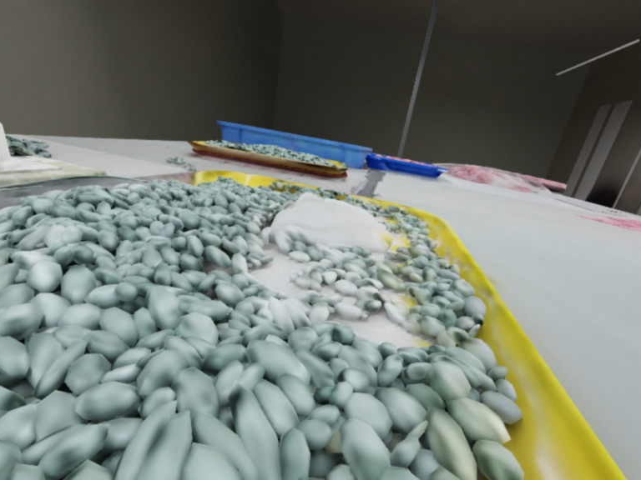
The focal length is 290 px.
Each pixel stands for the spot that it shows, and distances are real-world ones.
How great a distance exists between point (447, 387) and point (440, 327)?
3.5cm

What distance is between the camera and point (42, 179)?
192 mm

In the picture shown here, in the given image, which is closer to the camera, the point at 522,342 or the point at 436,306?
the point at 522,342

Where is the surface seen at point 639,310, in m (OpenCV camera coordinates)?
(0.175, 0.039, 0.154)

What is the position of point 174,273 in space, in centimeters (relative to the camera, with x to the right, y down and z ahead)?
(-4.3, 1.0, 8.8)

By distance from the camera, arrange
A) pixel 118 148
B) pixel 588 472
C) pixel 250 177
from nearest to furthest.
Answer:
pixel 588 472
pixel 250 177
pixel 118 148

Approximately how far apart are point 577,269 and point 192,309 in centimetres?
26.0

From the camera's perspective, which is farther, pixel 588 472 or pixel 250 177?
pixel 250 177

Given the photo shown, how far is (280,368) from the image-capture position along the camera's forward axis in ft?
0.186

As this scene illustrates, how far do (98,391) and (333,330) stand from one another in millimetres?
49

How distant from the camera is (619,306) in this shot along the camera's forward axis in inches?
6.09

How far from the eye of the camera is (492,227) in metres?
0.304

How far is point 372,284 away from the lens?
118mm

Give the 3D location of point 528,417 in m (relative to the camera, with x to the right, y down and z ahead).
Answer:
(0.046, 0.039, 0.063)

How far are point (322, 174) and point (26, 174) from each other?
0.316 metres

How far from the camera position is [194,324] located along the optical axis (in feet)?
0.226

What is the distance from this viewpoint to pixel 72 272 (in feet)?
0.248

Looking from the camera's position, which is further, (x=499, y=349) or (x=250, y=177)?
(x=250, y=177)

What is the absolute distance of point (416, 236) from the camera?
0.197 metres

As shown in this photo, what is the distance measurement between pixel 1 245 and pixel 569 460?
14.5 cm

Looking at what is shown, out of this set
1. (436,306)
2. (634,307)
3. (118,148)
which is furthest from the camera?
(118,148)

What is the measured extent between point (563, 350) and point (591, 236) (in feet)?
1.186

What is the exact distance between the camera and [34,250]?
87 millimetres
